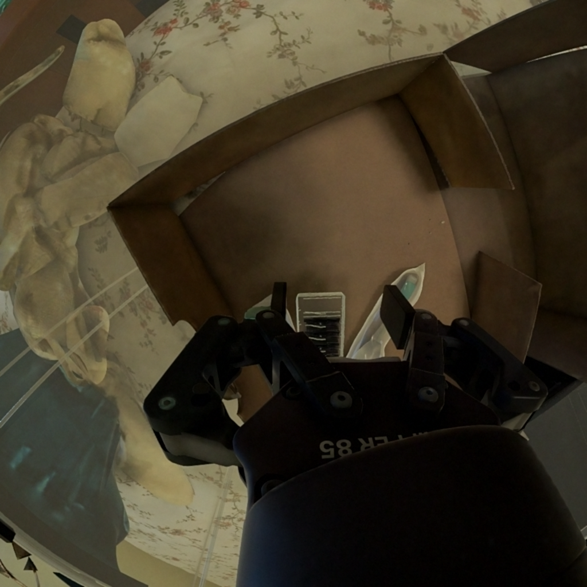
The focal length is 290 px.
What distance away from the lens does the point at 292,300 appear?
0.286 m

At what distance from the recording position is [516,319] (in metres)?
0.207

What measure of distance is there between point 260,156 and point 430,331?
0.210 m

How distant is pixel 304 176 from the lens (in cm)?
24.6

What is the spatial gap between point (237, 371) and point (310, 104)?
16.6cm

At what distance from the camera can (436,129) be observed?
0.642 feet

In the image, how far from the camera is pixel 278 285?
0.155 m

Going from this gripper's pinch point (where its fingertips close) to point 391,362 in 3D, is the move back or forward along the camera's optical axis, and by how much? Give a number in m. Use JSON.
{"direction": "back", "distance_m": 0.074}

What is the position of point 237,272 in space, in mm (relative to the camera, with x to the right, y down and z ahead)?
(-55, -21, 277)

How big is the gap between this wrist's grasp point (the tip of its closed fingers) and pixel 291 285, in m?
0.112

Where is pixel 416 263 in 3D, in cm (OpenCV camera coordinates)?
(12.3, -3.0, 27.0)

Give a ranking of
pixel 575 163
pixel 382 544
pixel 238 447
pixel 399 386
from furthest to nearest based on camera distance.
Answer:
pixel 575 163 → pixel 399 386 → pixel 238 447 → pixel 382 544

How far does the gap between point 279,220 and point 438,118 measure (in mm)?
168

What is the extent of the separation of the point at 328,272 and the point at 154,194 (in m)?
0.171

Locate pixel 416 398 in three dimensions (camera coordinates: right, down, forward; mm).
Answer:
(35, 30, 73)

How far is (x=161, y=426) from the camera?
7.0cm

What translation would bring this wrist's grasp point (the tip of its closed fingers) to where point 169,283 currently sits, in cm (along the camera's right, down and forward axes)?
(-11.7, -0.9, 3.2)

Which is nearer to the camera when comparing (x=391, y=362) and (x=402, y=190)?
(x=391, y=362)

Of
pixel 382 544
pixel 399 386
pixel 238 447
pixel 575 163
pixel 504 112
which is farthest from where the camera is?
pixel 504 112

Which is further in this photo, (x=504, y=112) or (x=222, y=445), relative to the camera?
(x=504, y=112)

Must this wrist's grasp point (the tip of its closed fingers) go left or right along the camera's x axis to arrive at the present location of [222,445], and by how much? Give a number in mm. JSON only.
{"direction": "left", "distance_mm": 44}

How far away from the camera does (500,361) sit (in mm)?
91

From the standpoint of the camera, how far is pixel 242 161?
0.240m

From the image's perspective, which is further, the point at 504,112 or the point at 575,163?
the point at 504,112

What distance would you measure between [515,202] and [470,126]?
0.136 meters

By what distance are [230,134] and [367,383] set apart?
15.7 cm

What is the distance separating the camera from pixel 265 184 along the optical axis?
0.816 feet
